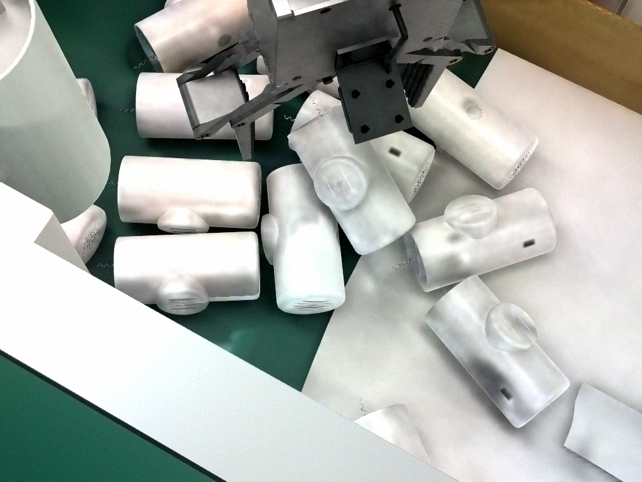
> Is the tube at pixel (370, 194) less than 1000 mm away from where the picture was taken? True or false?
True.
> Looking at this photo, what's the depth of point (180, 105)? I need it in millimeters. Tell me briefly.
Point (180, 105) appears at a camera distance of 720 mm.
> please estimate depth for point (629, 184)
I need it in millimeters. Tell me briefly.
The camera depth at point (629, 184) is 746 mm.
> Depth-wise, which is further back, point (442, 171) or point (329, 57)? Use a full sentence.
Between point (442, 171) and point (329, 57), the more distant from the lens is point (442, 171).
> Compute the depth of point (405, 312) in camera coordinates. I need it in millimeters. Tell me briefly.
The camera sees point (405, 312) at a depth of 712 mm.
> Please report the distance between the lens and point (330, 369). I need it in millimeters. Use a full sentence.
The estimated depth of point (330, 369) from the camera is 698 mm.
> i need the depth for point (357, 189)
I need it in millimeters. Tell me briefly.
The z-distance from the camera to point (357, 189) is 666 mm.
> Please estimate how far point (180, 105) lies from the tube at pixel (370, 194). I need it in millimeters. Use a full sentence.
The vector from point (180, 105) to the tube at pixel (370, 194) has a length of 149 mm.
